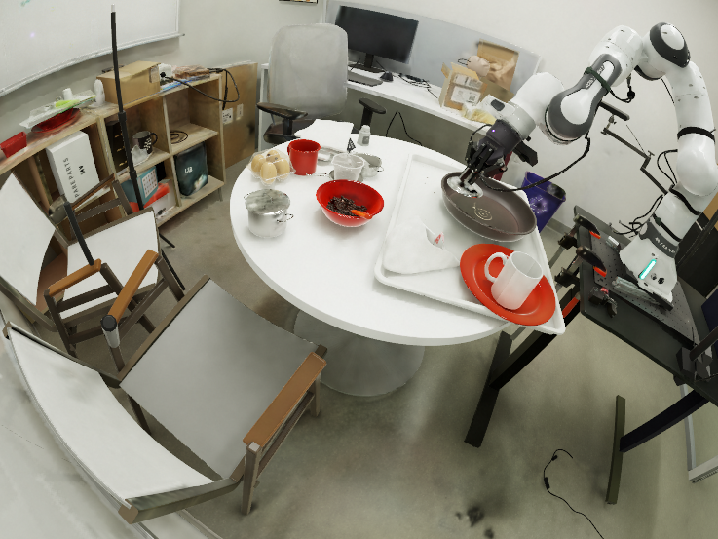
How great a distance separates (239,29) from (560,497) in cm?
306.7

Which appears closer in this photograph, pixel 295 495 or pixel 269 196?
pixel 269 196

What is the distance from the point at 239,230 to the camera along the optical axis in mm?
690

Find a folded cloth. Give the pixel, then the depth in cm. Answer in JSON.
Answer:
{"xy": [334, 134], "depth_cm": 97.6}

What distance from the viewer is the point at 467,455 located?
1.079 metres

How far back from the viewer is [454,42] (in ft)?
6.351

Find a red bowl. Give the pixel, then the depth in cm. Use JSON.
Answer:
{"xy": [365, 196], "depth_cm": 81.1}

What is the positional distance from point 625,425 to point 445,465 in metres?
1.150

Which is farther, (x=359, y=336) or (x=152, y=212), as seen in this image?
(x=359, y=336)

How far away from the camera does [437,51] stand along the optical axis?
2035 mm

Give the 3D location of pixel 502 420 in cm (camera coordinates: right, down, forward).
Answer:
(61.6, 65.0, 120.3)

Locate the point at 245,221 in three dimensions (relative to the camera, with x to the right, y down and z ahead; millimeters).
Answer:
(-263, -110, 714)

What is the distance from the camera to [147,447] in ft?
1.569

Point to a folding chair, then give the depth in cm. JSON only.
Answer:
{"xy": [213, 363], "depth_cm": 81.4}

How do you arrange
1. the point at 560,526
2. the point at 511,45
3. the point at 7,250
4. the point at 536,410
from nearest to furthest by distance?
1. the point at 7,250
2. the point at 560,526
3. the point at 536,410
4. the point at 511,45

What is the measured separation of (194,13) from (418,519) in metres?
2.591

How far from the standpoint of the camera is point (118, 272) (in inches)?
36.87

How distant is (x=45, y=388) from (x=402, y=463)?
43.32 inches

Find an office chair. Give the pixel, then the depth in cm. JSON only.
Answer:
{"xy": [323, 62], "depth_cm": 163.0}

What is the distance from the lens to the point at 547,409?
1.258 m

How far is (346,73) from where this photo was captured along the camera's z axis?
172.1 cm
